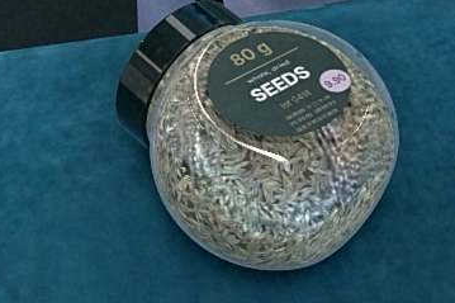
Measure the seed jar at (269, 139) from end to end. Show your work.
Physical size ≈ 9.6 cm
Edge pixels: (200, 245), (339, 36)
Size in the image = √((339 - 200)² + (245 - 36)²) = 251 px
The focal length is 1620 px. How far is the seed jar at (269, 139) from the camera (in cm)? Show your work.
Depth = focal length · physical size / size in the image = 1620 · 9.6 / 251 = 62.0 cm
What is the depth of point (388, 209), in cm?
64.9
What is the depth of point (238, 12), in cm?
95.7
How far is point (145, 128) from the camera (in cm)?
63.5
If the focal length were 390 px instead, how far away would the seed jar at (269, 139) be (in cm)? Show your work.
Depth = focal length · physical size / size in the image = 390 · 9.6 / 251 = 14.9 cm
